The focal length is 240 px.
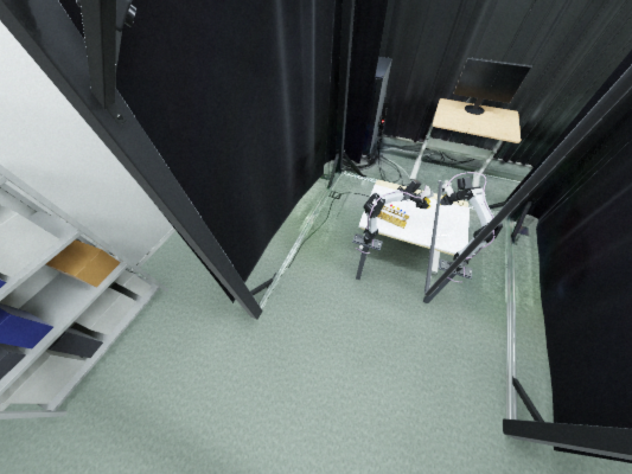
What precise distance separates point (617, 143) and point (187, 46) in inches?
110.77

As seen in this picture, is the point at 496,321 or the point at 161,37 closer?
the point at 161,37

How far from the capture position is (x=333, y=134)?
2.832 meters

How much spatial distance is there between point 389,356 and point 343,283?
27.39 inches

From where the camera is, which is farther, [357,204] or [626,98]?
[357,204]

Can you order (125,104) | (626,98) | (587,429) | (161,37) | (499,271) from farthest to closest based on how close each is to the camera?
(499,271)
(626,98)
(587,429)
(161,37)
(125,104)

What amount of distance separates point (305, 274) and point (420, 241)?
42.39 inches

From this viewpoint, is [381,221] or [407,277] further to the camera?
[407,277]

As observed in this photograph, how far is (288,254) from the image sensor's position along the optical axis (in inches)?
93.65

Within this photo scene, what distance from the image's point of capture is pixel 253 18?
112.8 centimetres

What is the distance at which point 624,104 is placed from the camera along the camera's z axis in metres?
1.621

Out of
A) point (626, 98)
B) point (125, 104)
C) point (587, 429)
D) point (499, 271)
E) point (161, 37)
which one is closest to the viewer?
point (125, 104)

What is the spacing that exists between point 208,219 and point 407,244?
6.327 feet

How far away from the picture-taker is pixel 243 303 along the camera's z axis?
5.757ft

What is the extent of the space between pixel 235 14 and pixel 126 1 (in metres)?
0.732

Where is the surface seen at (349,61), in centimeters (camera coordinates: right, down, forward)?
(29.8, -156.3, 214.9)

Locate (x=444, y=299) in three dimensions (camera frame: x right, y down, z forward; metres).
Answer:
(1.146, 0.560, 2.142)

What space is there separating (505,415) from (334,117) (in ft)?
9.679

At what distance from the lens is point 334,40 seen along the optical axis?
2055 millimetres

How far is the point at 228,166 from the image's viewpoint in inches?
52.15

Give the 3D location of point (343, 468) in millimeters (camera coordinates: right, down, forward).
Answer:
(174, 1464, 1519)

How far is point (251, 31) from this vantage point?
3.787 ft

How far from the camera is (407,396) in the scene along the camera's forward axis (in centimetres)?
173.0
